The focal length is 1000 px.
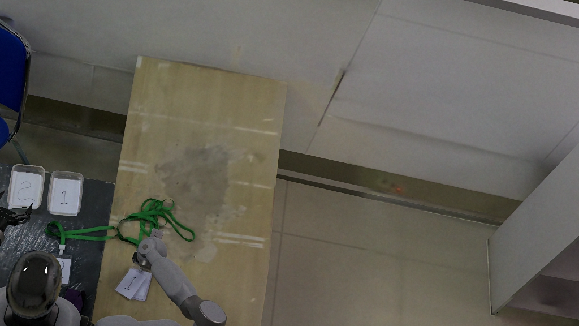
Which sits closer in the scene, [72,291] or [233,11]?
[72,291]

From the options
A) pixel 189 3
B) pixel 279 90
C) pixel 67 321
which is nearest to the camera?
pixel 67 321

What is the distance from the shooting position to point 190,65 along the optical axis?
4.048 meters

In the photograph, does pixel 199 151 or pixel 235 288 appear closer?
pixel 235 288

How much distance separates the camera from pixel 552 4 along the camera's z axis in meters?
3.547

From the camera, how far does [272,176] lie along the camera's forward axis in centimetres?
388.2

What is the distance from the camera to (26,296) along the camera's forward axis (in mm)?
2475

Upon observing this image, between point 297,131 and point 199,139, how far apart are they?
63.8cm

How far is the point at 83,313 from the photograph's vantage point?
3426 mm

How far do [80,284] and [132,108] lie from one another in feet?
2.512

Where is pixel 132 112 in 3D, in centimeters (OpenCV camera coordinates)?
(-61.2, -19.4, 387.2)

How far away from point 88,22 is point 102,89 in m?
0.452

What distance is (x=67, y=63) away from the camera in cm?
410.9

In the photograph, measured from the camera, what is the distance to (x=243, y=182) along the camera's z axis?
3.836 metres

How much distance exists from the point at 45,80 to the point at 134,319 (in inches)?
66.68

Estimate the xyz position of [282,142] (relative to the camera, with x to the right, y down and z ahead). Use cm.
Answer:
(-2.9, -9.3, 447.7)

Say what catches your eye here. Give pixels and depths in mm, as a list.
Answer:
- clear plastic tray (68,184): 3653 mm
- white badge (132,288): 3499 mm

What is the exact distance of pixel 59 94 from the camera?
14.140ft
